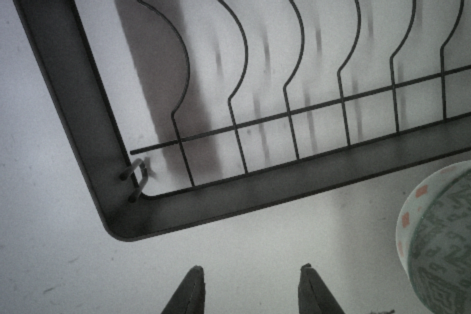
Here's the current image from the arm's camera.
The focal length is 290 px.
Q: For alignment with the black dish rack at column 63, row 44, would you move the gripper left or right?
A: Left.
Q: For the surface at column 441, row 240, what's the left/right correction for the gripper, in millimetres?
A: 157 mm right.
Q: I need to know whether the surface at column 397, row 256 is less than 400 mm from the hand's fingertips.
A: Yes.
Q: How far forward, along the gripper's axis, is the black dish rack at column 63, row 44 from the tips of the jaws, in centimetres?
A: 7.8 cm.
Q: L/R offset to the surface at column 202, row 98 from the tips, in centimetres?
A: 3.2 cm left.
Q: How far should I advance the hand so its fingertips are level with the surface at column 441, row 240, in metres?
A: 0.102 m.
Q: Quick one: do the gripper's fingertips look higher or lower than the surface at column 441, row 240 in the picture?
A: Lower.
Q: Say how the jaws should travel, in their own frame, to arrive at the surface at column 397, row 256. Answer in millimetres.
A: 127 mm right, 114 mm down, 105 mm forward.
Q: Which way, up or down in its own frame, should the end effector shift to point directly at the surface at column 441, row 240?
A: Down.
